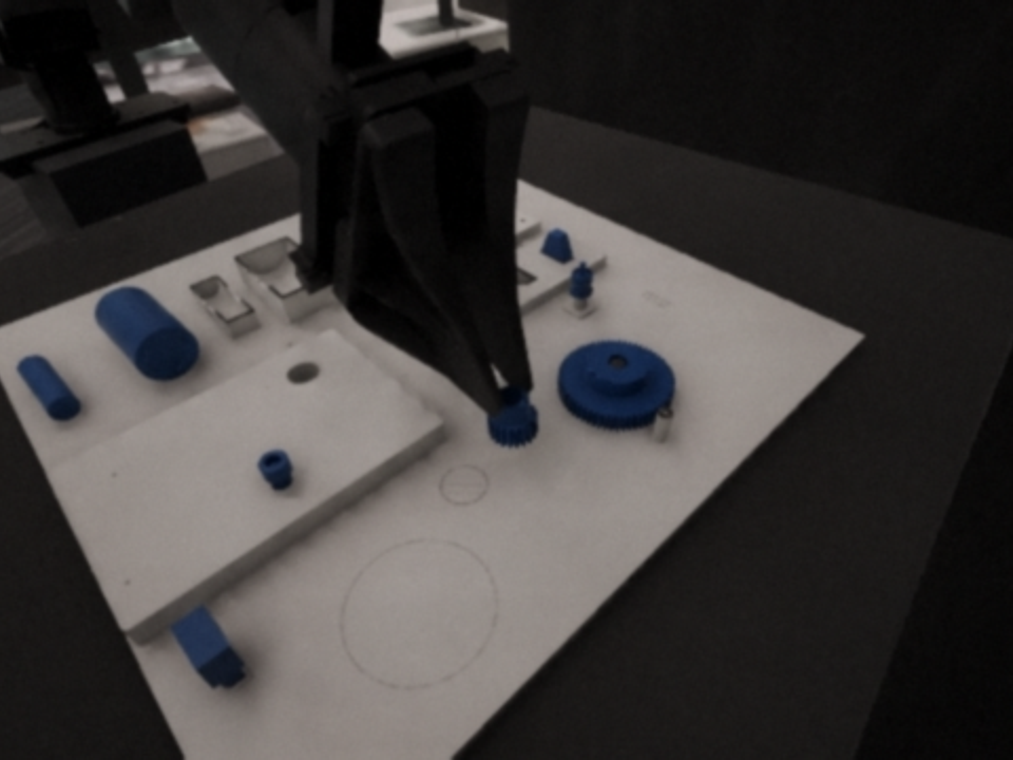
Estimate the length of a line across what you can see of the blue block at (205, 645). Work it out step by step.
Physical size ≈ 3.2 cm
Opposite edges: (185, 615), (232, 685)
Size in the image = √((232 − 185)² + (685 − 615)²) = 84 px
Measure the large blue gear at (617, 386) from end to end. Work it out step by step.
Physical size ≈ 6.2 cm
Opposite edges: (557, 386), (674, 386)
Size in the image = 674 − 557 = 117 px
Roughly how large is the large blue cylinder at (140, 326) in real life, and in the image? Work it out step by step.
Physical size ≈ 6.4 cm
Opposite edges: (107, 293), (185, 371)
Size in the image = √((185 − 107)² + (371 − 293)²) = 110 px
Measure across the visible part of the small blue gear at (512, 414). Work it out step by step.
Physical size ≈ 2.6 cm
Opposite edges: (512, 386), (512, 447)
Size in the image = 447 − 386 = 61 px
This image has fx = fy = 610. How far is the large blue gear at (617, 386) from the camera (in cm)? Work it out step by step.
Distance = focal length × physical size / size in the image = 610 × 6.2 / 117 = 32.3 cm
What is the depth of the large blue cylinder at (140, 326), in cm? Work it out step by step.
Distance = focal length × physical size / size in the image = 610 × 6.4 / 110 = 35.5 cm
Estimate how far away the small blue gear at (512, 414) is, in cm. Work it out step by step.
Distance = focal length × physical size / size in the image = 610 × 2.6 / 61 = 26.0 cm
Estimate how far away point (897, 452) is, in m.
0.306
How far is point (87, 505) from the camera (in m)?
0.264
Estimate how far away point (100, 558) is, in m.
0.245
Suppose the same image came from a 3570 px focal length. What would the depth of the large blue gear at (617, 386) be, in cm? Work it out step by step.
Distance = focal length × physical size / size in the image = 3570 × 6.2 / 117 = 189.2 cm
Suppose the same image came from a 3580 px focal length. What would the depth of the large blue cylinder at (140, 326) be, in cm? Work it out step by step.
Distance = focal length × physical size / size in the image = 3580 × 6.4 / 110 = 208.3 cm
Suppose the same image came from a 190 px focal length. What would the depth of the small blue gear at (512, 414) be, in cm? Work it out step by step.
Distance = focal length × physical size / size in the image = 190 × 2.6 / 61 = 8.1 cm
